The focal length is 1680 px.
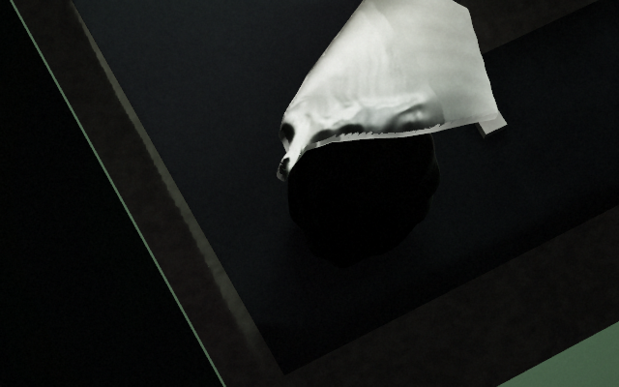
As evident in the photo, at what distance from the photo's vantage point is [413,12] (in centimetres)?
355.5

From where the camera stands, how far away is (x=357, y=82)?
11.443 ft

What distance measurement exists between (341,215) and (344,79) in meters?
0.30

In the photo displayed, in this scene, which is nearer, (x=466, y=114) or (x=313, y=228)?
(x=466, y=114)

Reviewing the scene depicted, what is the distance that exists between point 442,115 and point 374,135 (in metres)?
0.15

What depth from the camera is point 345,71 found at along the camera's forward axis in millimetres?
3492

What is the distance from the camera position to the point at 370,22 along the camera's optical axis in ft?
11.60

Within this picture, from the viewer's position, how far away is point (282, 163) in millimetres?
3402

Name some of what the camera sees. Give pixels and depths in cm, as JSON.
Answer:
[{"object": "white sheet", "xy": [420, 51], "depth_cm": 352.4}]

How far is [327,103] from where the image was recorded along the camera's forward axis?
3.47 m

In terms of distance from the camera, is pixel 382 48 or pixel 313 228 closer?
pixel 382 48

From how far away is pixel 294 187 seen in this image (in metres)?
3.77

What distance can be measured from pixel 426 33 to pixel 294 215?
0.56m

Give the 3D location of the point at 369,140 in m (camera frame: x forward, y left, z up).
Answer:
(3.554, -0.128, 0.112)

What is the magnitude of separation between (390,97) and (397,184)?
0.20m

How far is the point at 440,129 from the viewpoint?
11.464ft

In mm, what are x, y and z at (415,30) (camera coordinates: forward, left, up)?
(3540, -223, 344)
